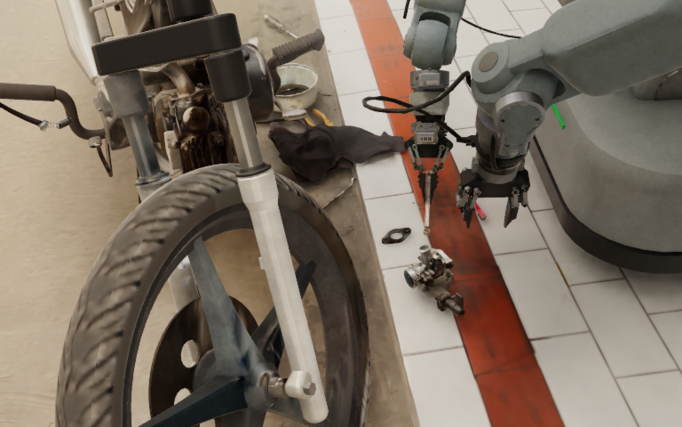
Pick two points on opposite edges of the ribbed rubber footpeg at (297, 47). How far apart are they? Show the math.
Real span ≈ 10.0 cm
Edge pixels: (276, 57), (324, 36)
Apparent span = √((324 − 276)² + (57 − 36)²) = 52 px
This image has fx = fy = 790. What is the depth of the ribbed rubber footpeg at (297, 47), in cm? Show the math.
Depth = focal length × real span ÷ apparent span = 790 × 10.0 ÷ 52 = 151.9 cm
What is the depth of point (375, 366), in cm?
133.5
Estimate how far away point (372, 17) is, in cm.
223.6
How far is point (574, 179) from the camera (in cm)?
134.6
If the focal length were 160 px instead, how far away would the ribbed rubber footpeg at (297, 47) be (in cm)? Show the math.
Depth = focal length × real span ÷ apparent span = 160 × 10.0 ÷ 52 = 30.8 cm
